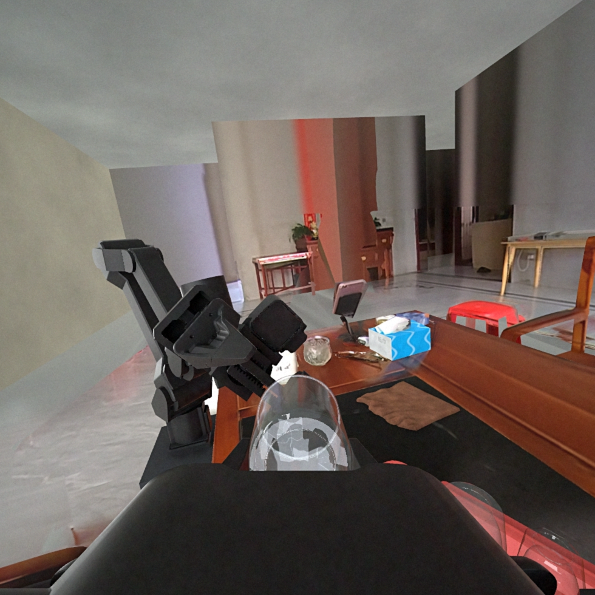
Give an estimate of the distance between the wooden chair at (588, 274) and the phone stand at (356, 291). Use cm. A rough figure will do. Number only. 108
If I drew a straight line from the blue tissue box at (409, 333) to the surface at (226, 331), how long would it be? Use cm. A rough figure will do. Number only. 61
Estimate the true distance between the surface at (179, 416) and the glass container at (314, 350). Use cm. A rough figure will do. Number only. 36
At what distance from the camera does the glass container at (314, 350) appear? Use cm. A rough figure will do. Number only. 71
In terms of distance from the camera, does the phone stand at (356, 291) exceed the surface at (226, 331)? yes
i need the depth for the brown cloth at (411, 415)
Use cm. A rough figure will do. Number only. 48
